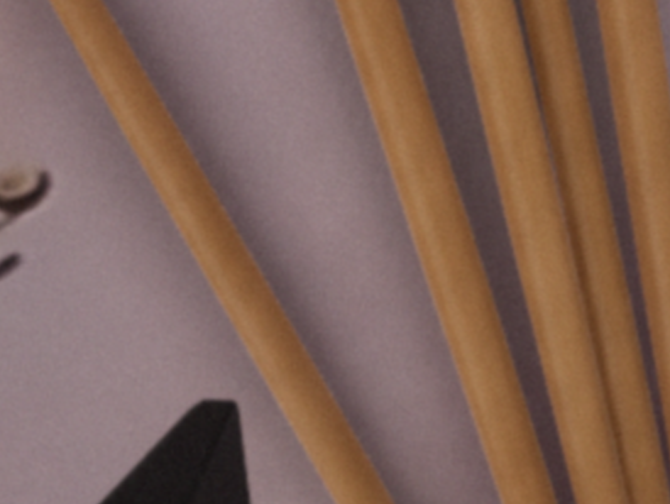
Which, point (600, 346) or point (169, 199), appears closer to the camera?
point (169, 199)

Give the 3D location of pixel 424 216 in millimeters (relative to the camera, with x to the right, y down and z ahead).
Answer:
(10, -4, 161)

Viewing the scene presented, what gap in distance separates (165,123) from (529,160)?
0.04m

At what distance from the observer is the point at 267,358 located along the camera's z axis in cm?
16.4

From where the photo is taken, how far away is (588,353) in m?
0.18

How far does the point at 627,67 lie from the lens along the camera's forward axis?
0.529 feet

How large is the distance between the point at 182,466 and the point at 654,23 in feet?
0.29

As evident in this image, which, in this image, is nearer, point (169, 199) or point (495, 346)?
point (169, 199)

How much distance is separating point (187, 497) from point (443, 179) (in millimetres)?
74

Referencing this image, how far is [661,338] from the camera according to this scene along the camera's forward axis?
7.23 inches

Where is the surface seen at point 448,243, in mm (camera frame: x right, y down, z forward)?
(13, -1, 163)

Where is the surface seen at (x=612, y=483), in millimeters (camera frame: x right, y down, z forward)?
(37, 31, 190)

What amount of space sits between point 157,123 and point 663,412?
8.6 centimetres

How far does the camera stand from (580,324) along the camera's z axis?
176 mm

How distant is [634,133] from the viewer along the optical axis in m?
0.17

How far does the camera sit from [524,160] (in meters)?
0.16

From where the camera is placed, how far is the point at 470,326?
0.17 metres

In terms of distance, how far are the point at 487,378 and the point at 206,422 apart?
0.248 feet

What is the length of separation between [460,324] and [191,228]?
36mm

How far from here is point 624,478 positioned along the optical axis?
0.636ft
